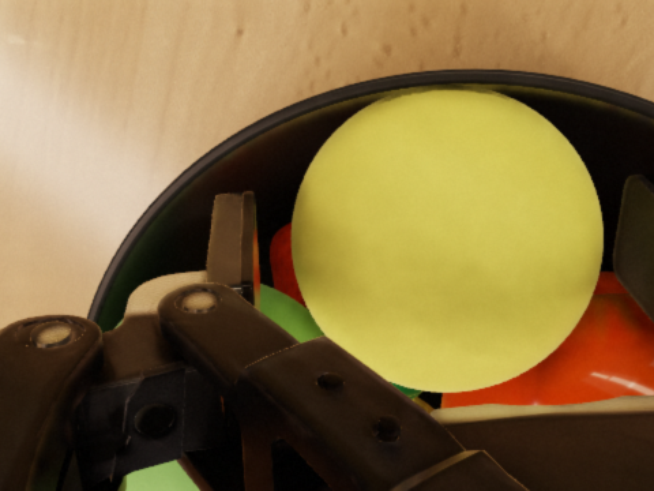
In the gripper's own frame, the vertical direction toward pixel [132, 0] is up.
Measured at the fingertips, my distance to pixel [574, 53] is 7 cm.
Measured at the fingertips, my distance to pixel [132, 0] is 10 cm.
